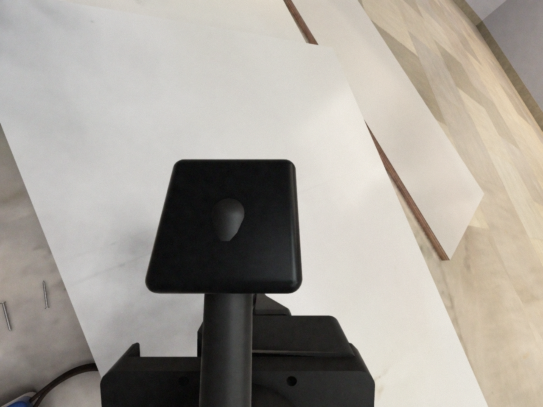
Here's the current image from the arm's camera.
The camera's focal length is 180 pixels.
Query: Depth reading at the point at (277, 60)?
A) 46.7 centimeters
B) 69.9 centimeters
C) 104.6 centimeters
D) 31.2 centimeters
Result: D)
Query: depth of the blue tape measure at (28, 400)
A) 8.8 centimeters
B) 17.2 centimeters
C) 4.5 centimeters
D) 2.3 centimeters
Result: B)
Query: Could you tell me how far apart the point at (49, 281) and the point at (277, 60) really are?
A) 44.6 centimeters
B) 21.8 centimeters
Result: A)
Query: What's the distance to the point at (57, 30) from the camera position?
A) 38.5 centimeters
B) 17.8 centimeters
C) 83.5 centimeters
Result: B)
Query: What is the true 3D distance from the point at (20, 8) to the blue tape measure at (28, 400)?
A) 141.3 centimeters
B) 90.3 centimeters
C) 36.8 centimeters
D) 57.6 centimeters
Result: C)
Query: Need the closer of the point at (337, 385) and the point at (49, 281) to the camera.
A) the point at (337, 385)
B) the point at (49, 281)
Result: A)
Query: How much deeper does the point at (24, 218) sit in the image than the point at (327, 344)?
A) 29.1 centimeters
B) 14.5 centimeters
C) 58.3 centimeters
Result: B)
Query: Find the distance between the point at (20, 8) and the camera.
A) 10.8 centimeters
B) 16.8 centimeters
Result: B)
